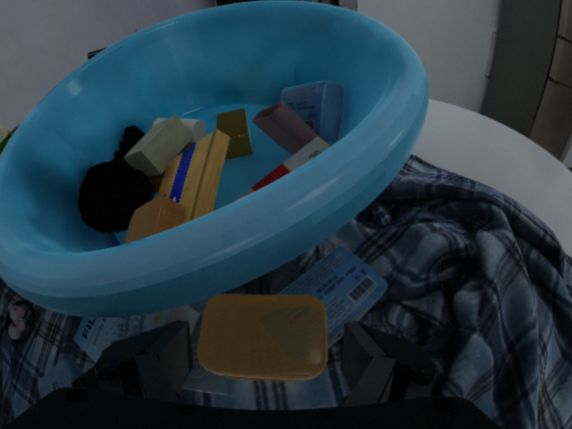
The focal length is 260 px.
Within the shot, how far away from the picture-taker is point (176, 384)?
8.5 centimetres

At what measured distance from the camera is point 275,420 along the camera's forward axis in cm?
3.4

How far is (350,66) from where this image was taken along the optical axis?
0.169 meters

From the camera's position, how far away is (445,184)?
17.4cm

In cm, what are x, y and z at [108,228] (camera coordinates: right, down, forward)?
(-13.4, 1.1, 16.3)

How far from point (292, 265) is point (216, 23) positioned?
0.261 m

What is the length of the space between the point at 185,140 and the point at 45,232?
135 millimetres

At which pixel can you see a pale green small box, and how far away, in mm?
[159, 152], 183 mm

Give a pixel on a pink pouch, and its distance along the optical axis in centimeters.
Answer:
[273, 124], 17.2 centimeters

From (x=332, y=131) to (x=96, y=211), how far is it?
7.23 inches

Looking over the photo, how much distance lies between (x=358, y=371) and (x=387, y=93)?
0.110 meters

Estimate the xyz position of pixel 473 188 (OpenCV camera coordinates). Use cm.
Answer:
(14.2, -1.9, 16.0)

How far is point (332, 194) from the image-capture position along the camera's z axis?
6.1cm

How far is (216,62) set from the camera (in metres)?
0.255

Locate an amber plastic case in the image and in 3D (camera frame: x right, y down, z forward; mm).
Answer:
[250, 347], at (-16, 62, 109)

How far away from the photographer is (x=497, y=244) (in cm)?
12.3

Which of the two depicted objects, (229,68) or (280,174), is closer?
(280,174)

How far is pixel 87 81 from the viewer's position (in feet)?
0.610

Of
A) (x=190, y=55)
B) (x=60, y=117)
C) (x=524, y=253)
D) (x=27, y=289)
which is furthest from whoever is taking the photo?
(x=190, y=55)

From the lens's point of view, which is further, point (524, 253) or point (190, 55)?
point (190, 55)
